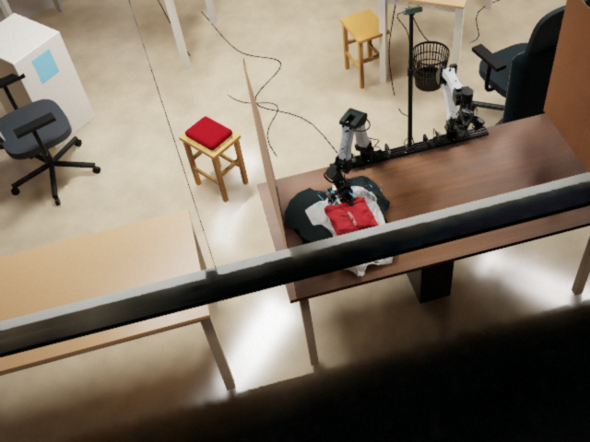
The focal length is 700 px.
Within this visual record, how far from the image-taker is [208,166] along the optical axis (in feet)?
16.52

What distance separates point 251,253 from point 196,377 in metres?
0.90

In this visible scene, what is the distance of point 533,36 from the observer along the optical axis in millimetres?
4032

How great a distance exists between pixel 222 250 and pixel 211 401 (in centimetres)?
105.2

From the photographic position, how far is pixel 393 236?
302.7cm

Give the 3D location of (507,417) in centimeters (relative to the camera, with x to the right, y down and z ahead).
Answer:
(109.1, 101.1, 361.6)

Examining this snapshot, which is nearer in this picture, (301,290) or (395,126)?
(301,290)

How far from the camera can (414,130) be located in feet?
16.57

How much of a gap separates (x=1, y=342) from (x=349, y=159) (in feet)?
6.00

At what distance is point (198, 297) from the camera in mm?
2926

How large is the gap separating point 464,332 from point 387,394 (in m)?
0.58

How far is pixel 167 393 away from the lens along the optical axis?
3908 mm

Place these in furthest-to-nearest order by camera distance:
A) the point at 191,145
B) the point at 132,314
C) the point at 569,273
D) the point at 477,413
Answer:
1. the point at 191,145
2. the point at 569,273
3. the point at 477,413
4. the point at 132,314

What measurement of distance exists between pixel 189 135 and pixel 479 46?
6.366 feet

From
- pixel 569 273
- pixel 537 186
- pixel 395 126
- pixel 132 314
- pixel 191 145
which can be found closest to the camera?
pixel 132 314

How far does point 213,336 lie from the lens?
3.46m

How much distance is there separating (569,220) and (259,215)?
200.1cm

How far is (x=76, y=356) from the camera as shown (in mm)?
4124

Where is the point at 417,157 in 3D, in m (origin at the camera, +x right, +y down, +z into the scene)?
(0.668, -0.346, 3.852)

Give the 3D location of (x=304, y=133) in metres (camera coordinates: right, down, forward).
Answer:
(0.071, -0.645, 5.154)

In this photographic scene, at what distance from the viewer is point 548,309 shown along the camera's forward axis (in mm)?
3995

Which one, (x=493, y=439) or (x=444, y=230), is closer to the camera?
(x=444, y=230)

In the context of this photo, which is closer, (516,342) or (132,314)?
(132,314)
